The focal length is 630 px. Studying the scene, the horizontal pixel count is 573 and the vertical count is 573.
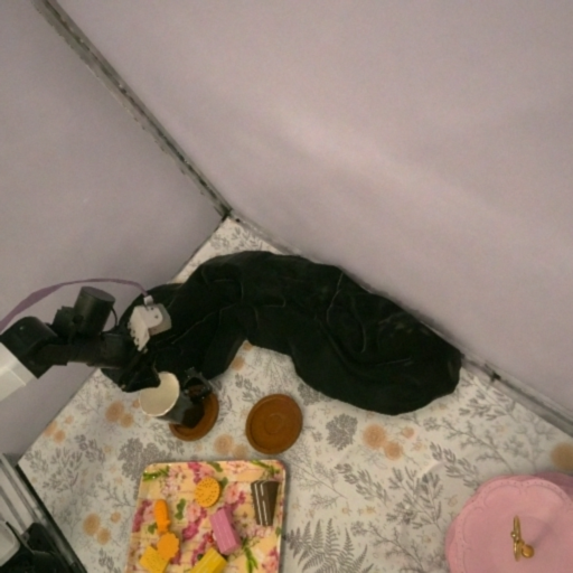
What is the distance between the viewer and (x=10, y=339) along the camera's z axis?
3.043 ft

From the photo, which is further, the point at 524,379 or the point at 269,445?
the point at 269,445

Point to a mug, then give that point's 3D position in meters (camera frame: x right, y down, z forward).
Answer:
[180, 414], at (-0.192, 0.232, 1.140)

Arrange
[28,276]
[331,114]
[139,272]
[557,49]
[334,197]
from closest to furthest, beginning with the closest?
[557,49] → [331,114] → [334,197] → [28,276] → [139,272]

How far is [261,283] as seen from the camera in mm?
1232

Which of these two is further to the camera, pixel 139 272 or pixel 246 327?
pixel 139 272

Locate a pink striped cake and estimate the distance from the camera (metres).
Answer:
(229, 536), 1.041 metres

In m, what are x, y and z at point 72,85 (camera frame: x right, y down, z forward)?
(-0.380, -0.357, 1.115)

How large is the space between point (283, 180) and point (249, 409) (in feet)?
1.460

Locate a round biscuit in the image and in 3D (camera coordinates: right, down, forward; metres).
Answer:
(207, 492), at (-0.140, 0.366, 1.115)

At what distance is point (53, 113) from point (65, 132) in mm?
42

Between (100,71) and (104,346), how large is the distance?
0.486 metres

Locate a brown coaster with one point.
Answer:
(276, 426)

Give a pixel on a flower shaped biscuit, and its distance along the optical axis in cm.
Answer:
(165,546), 108.2 cm

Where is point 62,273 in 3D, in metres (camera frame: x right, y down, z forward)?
(-0.456, -0.026, 1.276)

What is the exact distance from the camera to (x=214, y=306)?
1.274 m

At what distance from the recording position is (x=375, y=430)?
1055mm

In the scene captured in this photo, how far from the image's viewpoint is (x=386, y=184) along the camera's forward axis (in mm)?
705

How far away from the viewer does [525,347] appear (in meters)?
0.855

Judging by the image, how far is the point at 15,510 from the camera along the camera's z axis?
1.297 metres

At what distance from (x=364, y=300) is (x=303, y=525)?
39.4cm

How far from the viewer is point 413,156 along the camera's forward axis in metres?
0.601

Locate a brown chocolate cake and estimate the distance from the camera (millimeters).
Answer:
(266, 508), 1046 millimeters
